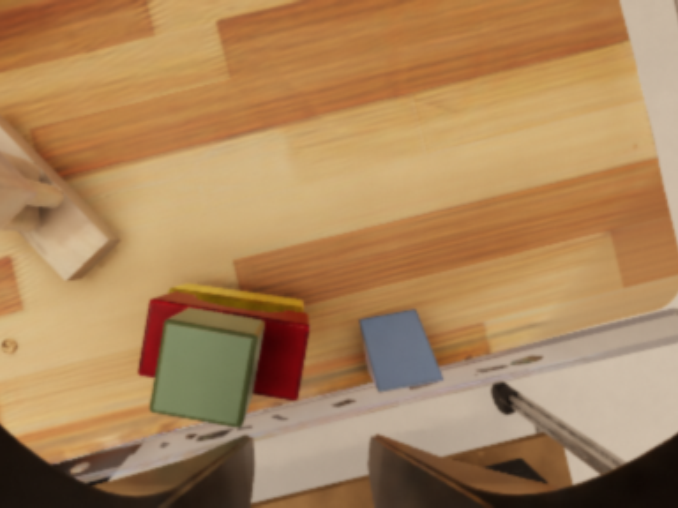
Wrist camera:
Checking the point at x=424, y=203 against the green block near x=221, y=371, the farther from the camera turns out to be the point at x=424, y=203.
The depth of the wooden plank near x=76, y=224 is 195 mm.
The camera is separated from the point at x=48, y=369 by 208 mm.
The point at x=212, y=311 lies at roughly 157 mm from the camera.
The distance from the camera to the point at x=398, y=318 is 219 mm.
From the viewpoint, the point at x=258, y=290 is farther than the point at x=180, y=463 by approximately 148 mm.
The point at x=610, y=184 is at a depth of 233 mm.
